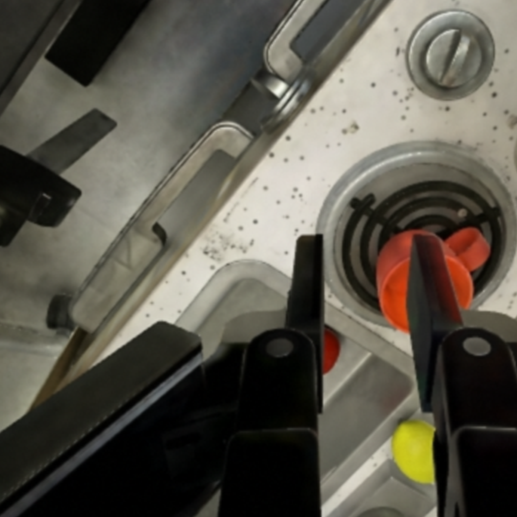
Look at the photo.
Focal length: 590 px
the spot at pixel (316, 168) vs the spot at pixel (92, 354) closer to fingers: The spot at pixel (316, 168).
the hob knob located at (449, 58) offset from fingertips: 2 inches right, then 0 inches up, then 8 inches forward.
